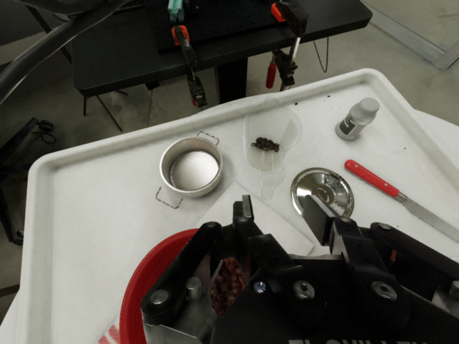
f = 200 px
the spot at <244, 175> horizontal side vs hand ... left
remaining stroke from the gripper tips to the clear measuring cup near <270, 164> ... 10.5 cm
gripper tip distance to the red handled knife near <452, 232> ... 31.7 cm
the spot at <100, 179> side-to-side offset relative to the gripper ... left 25.6 cm
the grey shaker near <360, 111> depth along approach from fingertips ... 17.7 cm
tool-frame move to the spot at <90, 93> ... left 28.5 cm, up 10.3 cm, forward 22.5 cm
alignment offset from the gripper's centerline to the grey shaker near <360, 111> ... right 15.9 cm, up 7.3 cm
